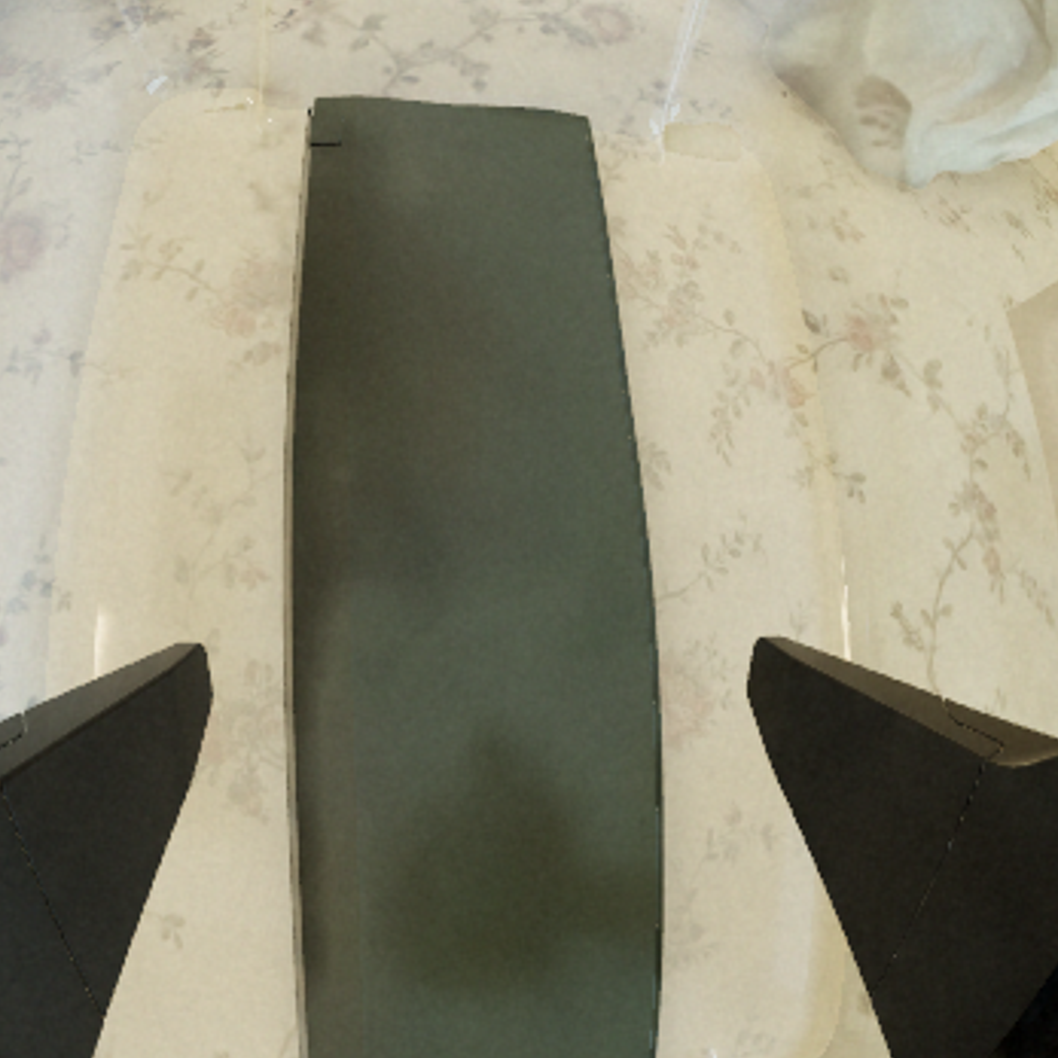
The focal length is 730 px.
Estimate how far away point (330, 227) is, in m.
0.257
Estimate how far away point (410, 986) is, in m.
0.214
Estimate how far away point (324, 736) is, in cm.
22.5
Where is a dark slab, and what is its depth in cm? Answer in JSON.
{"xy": [544, 867], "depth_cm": 22.6}
